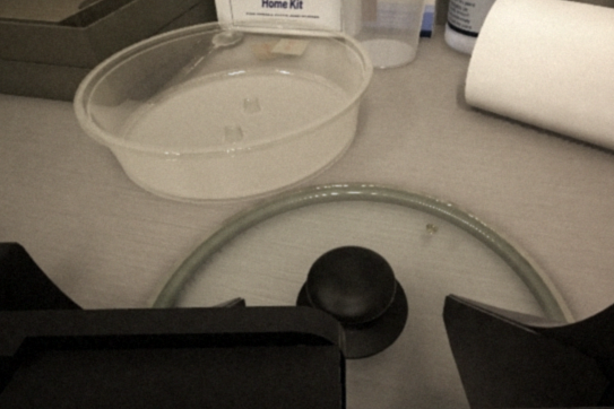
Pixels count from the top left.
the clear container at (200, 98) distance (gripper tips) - 36.9 cm.
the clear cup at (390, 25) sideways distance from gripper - Right 5.9 cm.
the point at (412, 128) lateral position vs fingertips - Right 7.1 cm.
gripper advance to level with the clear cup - 38.4 cm.
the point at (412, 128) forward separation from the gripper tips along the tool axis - 26.4 cm.
